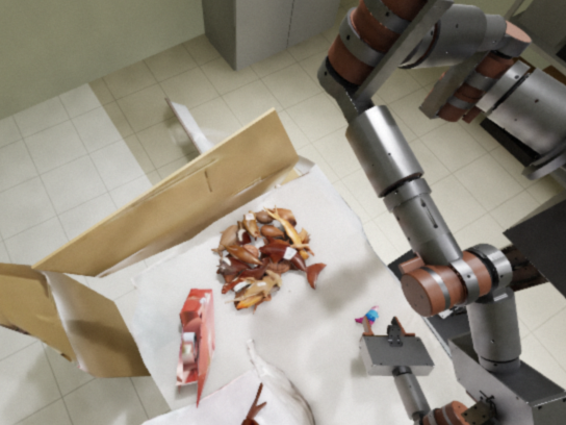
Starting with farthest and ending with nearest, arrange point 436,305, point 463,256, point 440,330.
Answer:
point 440,330
point 463,256
point 436,305

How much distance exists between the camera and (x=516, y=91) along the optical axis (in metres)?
0.643

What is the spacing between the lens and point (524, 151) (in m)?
0.687

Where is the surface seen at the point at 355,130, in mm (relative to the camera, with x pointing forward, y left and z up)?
(437, -85, 97)

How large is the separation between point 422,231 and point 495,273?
86mm

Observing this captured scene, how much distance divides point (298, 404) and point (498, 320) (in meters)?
0.574

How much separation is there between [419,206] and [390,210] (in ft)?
0.115

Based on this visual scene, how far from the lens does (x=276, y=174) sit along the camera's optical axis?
1.196m

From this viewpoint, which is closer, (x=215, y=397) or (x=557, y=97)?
(x=557, y=97)

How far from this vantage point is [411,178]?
40.9 cm

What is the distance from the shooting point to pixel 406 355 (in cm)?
73.1

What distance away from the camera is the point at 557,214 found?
0.655m

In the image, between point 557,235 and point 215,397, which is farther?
point 215,397

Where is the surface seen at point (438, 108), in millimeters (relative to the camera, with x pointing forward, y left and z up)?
(701, -292, 190)

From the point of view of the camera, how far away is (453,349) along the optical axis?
480mm

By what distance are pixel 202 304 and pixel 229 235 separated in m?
0.234

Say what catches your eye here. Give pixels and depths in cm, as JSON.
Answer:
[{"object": "red angular holder", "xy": [197, 308], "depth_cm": 79.7}, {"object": "tall cardboard sheet", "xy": [225, 174], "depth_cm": 88.9}]

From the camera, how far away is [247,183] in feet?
3.532
